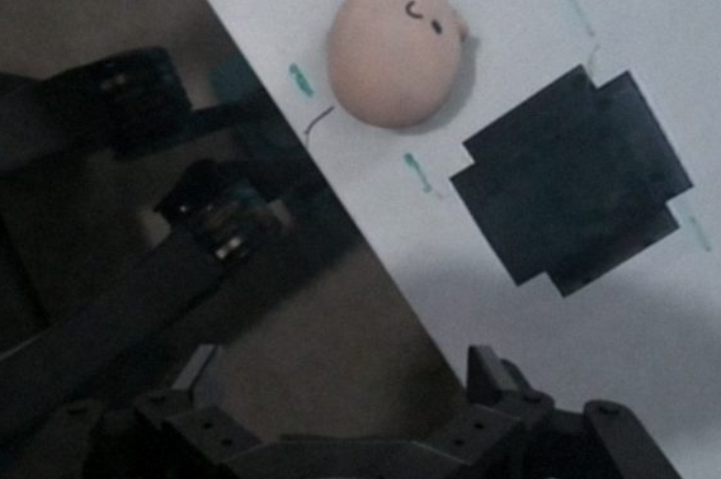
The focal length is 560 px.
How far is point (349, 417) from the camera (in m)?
1.274
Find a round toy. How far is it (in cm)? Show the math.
Location: (418, 44)
Edge pixels: (330, 33), (460, 63)
Size in pixels = √((460 − 330)² + (63 − 33)²) = 133 px
Physical size ≈ 8.5 cm
Distance = focal length × physical size / size in pixels = 560 × 8.5 / 133 = 35.8 cm
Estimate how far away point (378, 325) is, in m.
1.232
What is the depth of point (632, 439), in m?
0.131
